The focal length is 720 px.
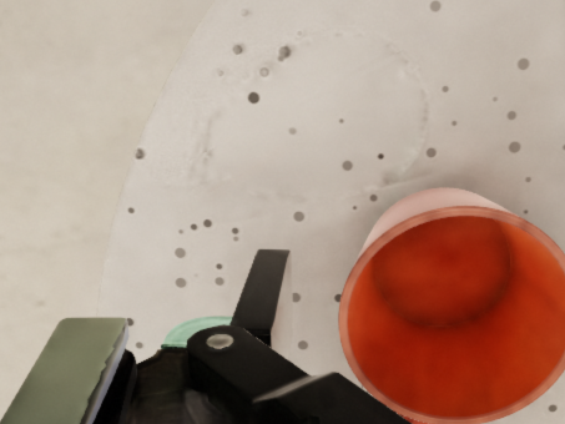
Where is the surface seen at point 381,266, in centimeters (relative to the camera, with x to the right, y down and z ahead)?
(2.9, 1.6, 20.8)

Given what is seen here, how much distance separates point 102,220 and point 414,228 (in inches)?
26.09

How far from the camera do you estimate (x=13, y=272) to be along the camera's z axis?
0.853 metres

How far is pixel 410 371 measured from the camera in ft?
0.632

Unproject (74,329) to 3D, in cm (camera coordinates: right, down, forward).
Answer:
(-3.1, 1.8, 10.8)

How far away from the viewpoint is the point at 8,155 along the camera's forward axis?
31.91 inches

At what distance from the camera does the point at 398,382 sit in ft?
0.611

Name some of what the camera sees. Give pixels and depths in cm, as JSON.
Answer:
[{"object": "red-orange cup", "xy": [488, 347], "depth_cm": 19.7}]

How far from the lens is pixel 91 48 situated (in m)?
0.767

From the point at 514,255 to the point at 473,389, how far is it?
41 millimetres

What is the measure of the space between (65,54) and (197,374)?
0.720 m

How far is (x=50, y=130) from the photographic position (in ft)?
2.616

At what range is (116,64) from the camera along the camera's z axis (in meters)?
0.769

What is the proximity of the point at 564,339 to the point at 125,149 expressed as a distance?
675 millimetres

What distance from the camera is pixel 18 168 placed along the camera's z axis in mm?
814
